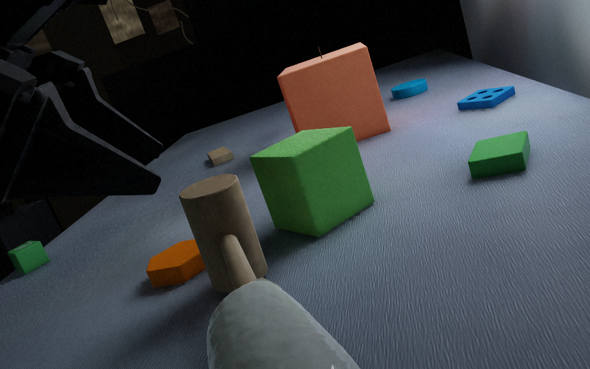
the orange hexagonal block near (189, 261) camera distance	37.2 cm
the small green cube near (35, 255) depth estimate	53.6 cm
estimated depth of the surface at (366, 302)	26.7 cm
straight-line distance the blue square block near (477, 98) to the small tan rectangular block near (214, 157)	35.4 cm
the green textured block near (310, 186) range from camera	35.8 cm
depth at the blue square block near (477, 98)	55.3 cm
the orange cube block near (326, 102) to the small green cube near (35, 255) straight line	34.7 cm
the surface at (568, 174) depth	33.0 cm
